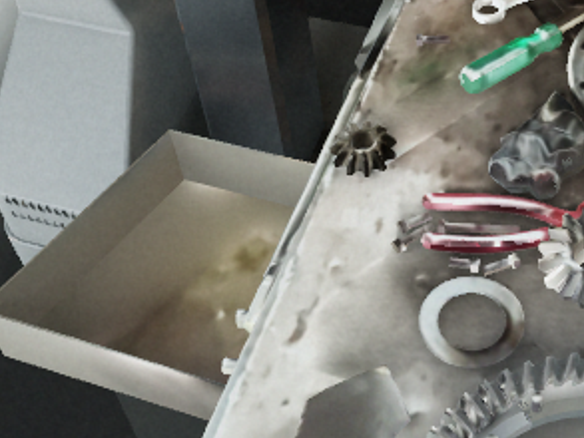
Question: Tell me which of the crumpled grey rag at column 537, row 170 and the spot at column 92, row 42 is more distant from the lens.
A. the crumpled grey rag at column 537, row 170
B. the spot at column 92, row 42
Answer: B

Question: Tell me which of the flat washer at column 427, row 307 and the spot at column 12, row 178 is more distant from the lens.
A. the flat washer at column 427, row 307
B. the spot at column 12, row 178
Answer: B

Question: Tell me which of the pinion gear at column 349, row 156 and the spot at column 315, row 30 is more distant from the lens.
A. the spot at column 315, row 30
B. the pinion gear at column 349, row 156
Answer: A

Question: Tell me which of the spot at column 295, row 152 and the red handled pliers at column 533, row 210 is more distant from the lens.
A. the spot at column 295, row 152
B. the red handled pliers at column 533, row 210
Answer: A

